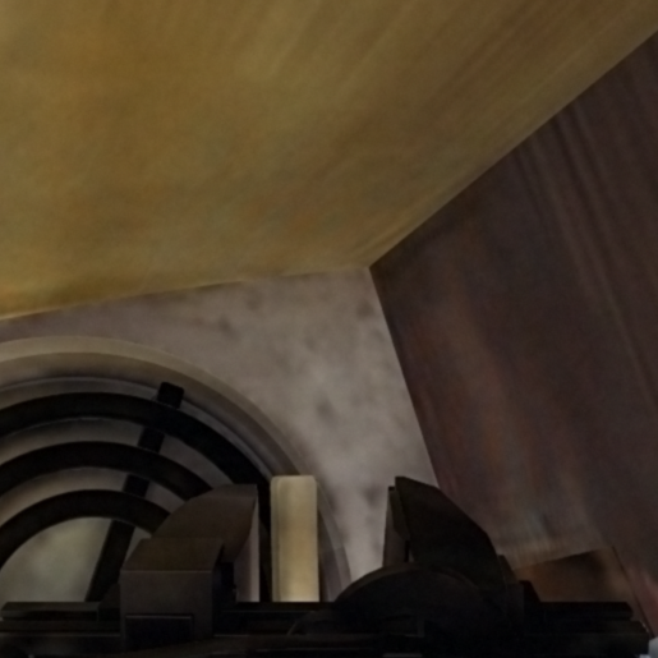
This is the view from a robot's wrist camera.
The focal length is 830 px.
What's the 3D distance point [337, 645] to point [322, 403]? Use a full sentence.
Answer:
Between point [337, 645] and point [322, 403], the distance is 13.5 cm.
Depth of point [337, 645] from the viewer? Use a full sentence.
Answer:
From the viewpoint of this photo, point [337, 645] is 10.7 cm away.
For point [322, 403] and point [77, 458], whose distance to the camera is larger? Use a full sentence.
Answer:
Comparing how far point [322, 403] and point [77, 458] are from the camera, the farther is point [322, 403].
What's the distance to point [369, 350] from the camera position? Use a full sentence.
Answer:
Point [369, 350] has a depth from the camera of 25.4 cm.
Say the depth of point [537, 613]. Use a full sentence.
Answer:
The estimated depth of point [537, 613] from the camera is 12.6 cm.
